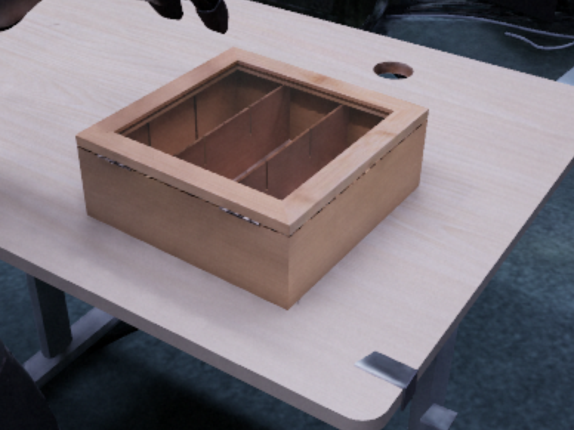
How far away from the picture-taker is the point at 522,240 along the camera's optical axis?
1834mm

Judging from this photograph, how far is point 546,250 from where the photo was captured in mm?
1806

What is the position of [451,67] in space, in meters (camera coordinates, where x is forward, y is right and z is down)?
(1.081, 0.203, -0.182)

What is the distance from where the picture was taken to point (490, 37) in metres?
2.668

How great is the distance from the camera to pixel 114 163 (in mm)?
747

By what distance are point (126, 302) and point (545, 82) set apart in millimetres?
601

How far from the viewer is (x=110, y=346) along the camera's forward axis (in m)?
1.553

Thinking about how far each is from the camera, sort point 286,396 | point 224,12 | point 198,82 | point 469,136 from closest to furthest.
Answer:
point 286,396 < point 224,12 < point 198,82 < point 469,136

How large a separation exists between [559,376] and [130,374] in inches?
29.17

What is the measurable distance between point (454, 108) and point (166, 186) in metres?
0.408

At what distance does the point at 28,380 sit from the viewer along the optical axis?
76.8 centimetres

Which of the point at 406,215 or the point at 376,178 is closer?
the point at 376,178

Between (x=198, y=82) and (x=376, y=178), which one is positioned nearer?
(x=376, y=178)

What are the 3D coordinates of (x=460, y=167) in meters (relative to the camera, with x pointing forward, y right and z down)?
(0.892, 0.177, -0.048)

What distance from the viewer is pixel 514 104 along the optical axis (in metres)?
1.005

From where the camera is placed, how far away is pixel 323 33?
1159mm

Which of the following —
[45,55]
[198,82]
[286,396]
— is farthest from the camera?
[45,55]

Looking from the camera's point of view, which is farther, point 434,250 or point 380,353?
point 434,250

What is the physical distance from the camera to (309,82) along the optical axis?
854 mm

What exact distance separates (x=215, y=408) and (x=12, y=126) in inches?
26.37

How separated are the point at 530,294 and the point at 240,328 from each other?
3.680ft

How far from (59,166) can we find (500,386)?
0.918 m

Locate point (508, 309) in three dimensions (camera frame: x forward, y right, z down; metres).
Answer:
(1.654, 0.417, 0.179)
